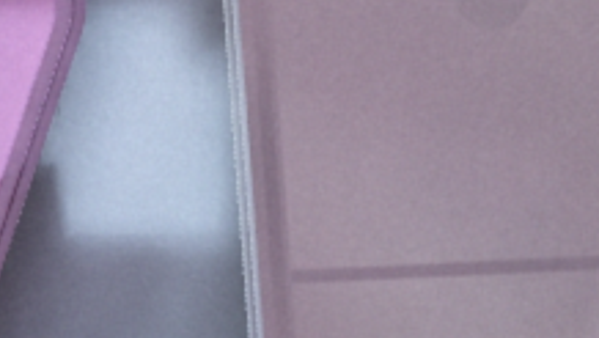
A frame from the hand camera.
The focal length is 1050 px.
[request] Give me the range from the camera to the spot at <67, 56>.
[reply] 0.157 m
[request] need distance the spot at <37, 20> to the spot at <39, 42>
[reply] 0.003 m
[request] Could you check if the spot at <53, 6> is closer to the camera than 0.1 m?
[reply] no
[request] Please report the distance between the lens and the spot at <39, 42>.
[reply] 0.147 m
